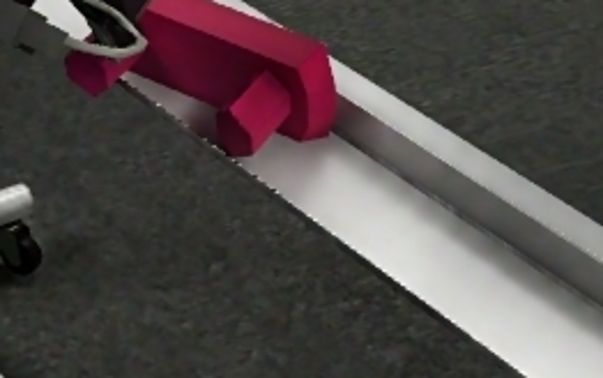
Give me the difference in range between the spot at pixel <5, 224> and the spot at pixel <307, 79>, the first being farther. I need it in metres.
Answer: About 0.95m
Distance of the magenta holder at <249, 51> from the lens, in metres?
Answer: About 0.70m
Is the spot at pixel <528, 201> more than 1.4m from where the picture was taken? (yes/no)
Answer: No
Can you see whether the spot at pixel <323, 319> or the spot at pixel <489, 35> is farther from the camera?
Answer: The spot at pixel <489, 35>
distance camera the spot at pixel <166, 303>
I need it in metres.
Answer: About 1.67m
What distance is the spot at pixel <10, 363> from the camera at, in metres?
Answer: About 1.55m
